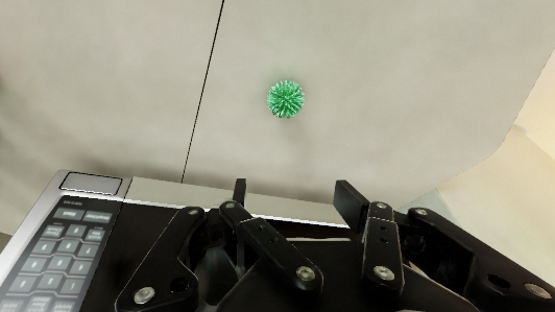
1. Is the surface at (x=148, y=0) left or right of the gripper, and by how much in cm? Return JSON. Positive means right.
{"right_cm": -11.2}
2. The surface at (x=20, y=86): lateral and vertical shift needed to align the TCP in cm? Return JSON. Positive means right and up.
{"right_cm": -27.2, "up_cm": 7.5}
3. Up or down from the gripper's aim in the wrist cam: how far to the green spiky ball at (x=288, y=101) in cm? Return JSON. Use signs: + is up.
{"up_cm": 6.0}
4. From the gripper's perspective, how far above or below its aim is the surface at (x=148, y=0) in cm? Return JSON. Positive means up.
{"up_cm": 14.1}
